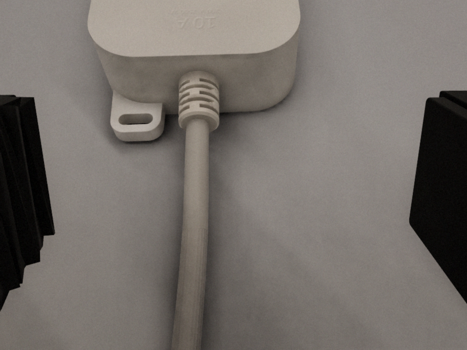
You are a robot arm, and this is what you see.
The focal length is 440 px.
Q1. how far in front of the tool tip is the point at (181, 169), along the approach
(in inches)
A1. 2.2 in

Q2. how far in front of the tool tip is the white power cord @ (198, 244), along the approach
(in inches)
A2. 0.8 in

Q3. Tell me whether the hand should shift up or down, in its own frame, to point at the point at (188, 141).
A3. down

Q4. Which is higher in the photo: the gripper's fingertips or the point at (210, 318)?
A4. the gripper's fingertips

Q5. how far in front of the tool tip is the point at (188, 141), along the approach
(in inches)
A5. 1.7 in

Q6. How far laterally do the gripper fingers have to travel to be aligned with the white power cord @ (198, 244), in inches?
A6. 0.4 in left

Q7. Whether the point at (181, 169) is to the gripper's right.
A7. nope

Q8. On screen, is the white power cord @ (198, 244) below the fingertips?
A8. yep

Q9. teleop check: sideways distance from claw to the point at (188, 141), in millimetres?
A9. 14 mm left

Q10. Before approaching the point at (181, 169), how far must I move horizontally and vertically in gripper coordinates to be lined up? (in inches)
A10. 0.7 in left / 1.0 in down

